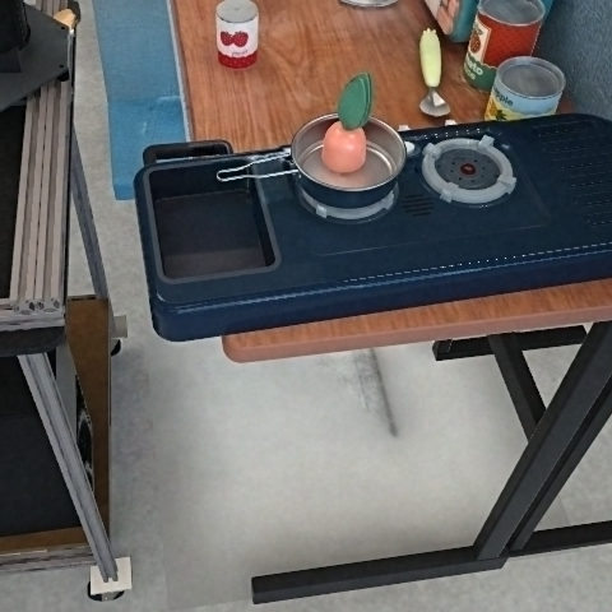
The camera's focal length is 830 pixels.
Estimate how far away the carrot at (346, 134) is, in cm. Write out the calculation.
Actual span ~ 8.5 cm
Opposite edges: (341, 172), (354, 76)
Span in pixels = sqrt((354 - 341)**2 + (172 - 76)**2) = 97 px
Depth = focal length * actual span / span in pixels = 830 * 8.5 / 97 = 72.7 cm
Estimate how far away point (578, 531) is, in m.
1.290
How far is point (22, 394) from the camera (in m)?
0.906
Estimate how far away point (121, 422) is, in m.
1.426
